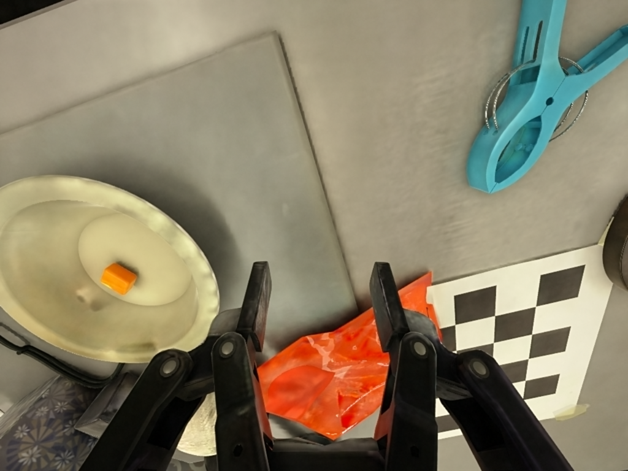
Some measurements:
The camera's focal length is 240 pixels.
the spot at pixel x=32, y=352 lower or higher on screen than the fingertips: lower
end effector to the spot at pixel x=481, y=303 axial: 1.7 in
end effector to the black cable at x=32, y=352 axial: 0.4 in
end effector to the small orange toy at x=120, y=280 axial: 1.2 in
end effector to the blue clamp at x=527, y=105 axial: 3.0 in
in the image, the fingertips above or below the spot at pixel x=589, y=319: above
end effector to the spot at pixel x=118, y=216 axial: 2.3 in
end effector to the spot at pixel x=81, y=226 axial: 2.2 in
